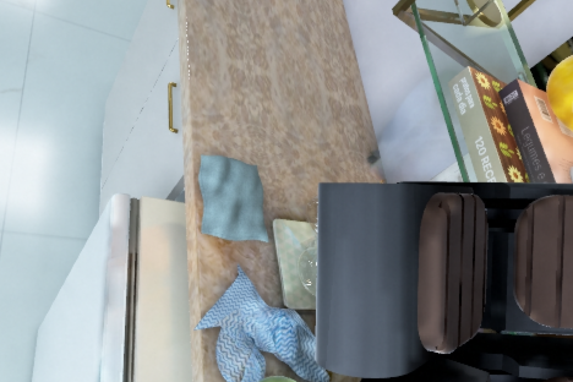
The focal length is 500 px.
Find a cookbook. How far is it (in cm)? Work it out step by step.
Position in the image: (471, 83)
Opposite edges: (462, 132), (507, 122)
Size in the image = sqrt((507 - 462)**2 + (132 - 122)**2) = 46 px
Actual size ~ 5.1 cm
Depth = focal length * actual size / size in the image = 500 * 5.1 / 46 = 55.4 cm
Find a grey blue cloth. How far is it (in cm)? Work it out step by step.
Position in the image: (228, 195)
Opposite edges: (203, 199), (263, 196)
Size in the image = sqrt((263 - 203)**2 + (199 - 196)**2) = 60 px
Actual size ~ 10.2 cm
Depth = focal length * actual size / size in the image = 500 * 10.2 / 60 = 85.0 cm
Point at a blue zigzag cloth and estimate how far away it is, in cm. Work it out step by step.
Position in the image: (241, 311)
Opposite edges: (226, 380), (296, 311)
Size in the image = sqrt((296 - 226)**2 + (380 - 311)**2) = 98 px
Actual size ~ 14.8 cm
Depth = focal length * actual size / size in the image = 500 * 14.8 / 98 = 75.5 cm
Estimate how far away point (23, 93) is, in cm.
163.9
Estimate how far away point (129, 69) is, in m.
1.424
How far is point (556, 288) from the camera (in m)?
0.067
